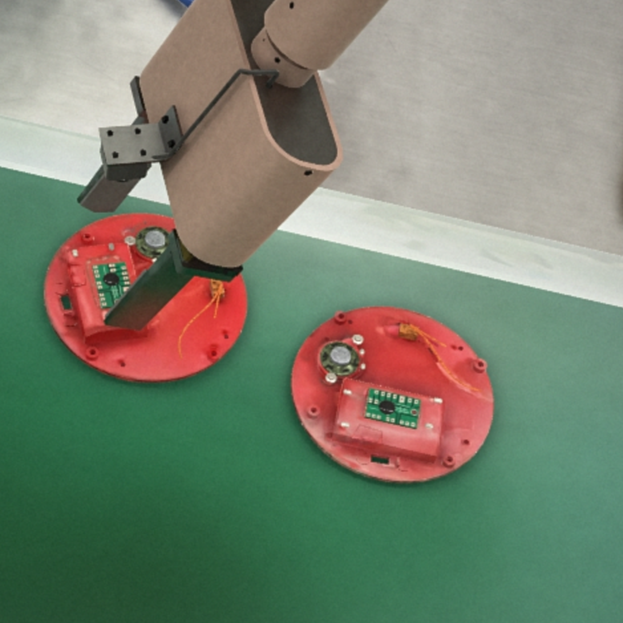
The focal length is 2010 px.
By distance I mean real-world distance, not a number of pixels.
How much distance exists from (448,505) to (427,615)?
0.076 m

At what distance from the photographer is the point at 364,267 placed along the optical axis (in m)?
1.302

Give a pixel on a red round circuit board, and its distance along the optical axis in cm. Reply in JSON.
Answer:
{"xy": [421, 411], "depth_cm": 122.4}

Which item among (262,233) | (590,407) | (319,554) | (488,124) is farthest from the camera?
(488,124)

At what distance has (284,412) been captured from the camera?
4.035 feet

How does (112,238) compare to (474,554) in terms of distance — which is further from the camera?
(112,238)

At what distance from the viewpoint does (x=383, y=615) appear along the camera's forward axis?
1163mm

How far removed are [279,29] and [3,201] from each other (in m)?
0.291

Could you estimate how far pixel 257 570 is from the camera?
3.824 ft

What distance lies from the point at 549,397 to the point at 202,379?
22.0cm

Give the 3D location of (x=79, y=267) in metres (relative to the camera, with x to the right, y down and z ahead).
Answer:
(-0.144, -0.027, 1.244)

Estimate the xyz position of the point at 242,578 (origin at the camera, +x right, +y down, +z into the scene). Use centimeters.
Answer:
(-4.0, 15.4, 116.1)

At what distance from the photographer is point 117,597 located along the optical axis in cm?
114.1

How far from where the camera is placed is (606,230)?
135.0 centimetres

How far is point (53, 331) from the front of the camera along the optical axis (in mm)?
1235

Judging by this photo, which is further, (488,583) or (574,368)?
(574,368)

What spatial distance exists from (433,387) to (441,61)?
10.84 inches

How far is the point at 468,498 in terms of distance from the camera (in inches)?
47.90
